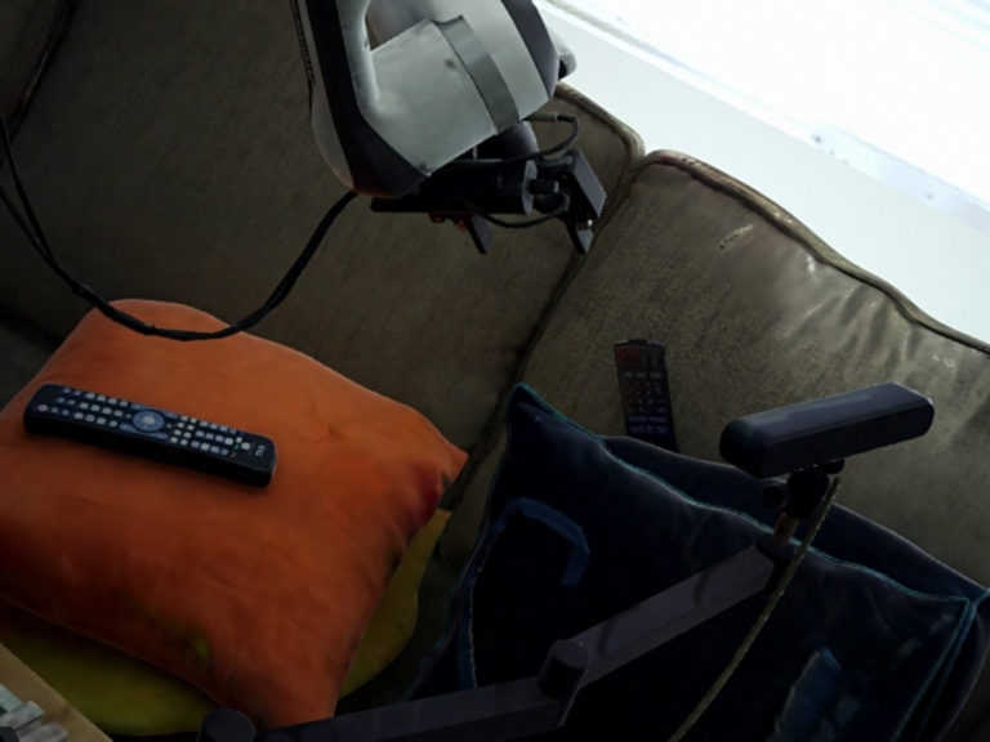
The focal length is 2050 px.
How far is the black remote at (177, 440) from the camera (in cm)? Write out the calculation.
True size ~ 21.4 cm
Endpoints: (25, 404), (275, 464)
Size in the image = sqrt((275 - 25)**2 + (464 - 404)**2) = 257 px
Depth = focal length * true size / size in the image = 2050 * 21.4 / 257 = 170.7 cm
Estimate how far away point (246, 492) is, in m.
1.737
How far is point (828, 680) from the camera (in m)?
1.678
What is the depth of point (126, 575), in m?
1.659
